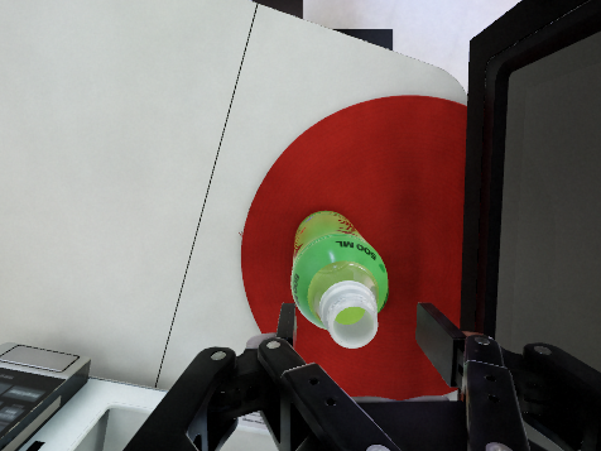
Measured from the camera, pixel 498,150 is 0.265m away.
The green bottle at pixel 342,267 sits 0.189m from the camera.
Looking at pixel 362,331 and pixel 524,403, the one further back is pixel 362,331.
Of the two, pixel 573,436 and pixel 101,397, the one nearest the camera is pixel 573,436.
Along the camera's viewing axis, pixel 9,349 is 0.341m out.
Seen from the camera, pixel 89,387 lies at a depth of 0.354m.
